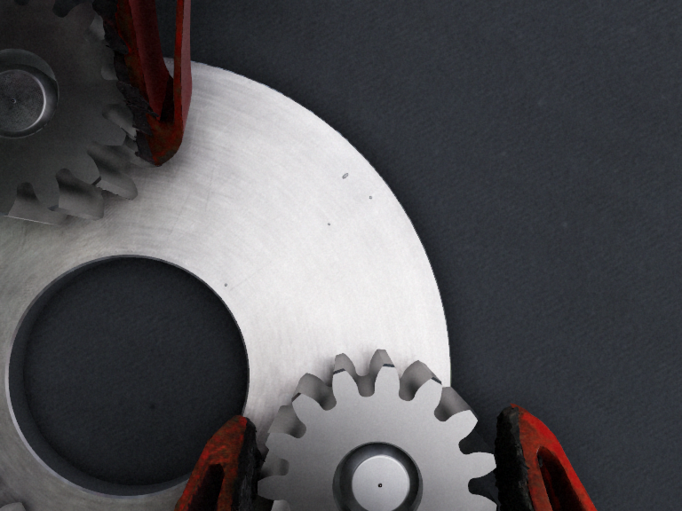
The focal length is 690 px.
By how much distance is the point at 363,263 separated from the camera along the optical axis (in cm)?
14.7

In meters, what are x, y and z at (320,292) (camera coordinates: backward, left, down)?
(-0.146, 0.004, 0.008)

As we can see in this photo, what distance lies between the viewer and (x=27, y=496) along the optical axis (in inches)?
5.70

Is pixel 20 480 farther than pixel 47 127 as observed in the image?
Yes

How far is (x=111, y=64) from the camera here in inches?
4.77

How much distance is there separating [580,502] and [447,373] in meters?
0.042

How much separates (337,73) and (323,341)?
0.198ft

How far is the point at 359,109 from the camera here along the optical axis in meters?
0.156

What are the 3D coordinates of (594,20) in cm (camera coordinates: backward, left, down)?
(-15.7, -5.8, -5.4)

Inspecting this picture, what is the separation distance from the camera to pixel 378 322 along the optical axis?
0.480ft

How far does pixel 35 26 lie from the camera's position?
12.0 cm

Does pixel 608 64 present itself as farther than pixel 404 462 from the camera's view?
Yes

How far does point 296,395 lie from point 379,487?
0.071ft

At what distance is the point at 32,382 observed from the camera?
0.153 m

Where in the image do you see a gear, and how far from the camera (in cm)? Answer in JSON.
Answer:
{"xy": [382, 410], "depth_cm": 11.9}

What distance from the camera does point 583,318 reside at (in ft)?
0.509

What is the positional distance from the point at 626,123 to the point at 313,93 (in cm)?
7.1
